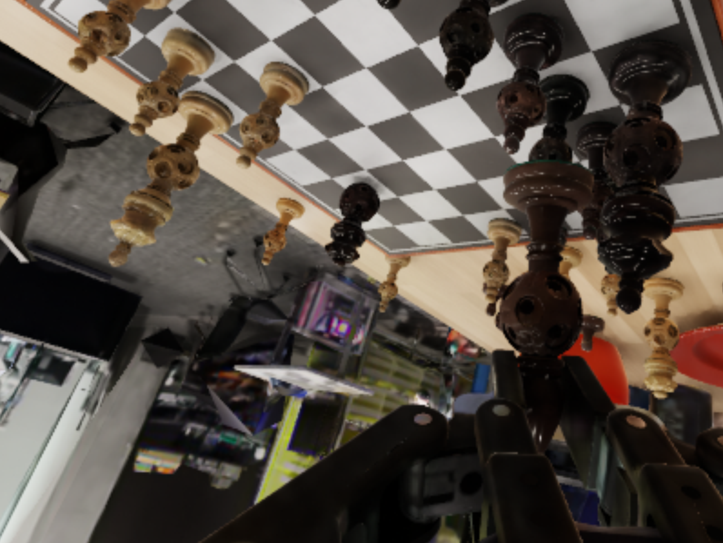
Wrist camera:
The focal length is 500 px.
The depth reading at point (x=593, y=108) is 0.24 meters.
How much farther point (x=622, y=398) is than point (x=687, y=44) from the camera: 0.41 meters.
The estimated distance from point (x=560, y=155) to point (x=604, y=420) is 0.14 meters.
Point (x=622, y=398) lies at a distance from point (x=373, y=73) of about 0.53 meters.
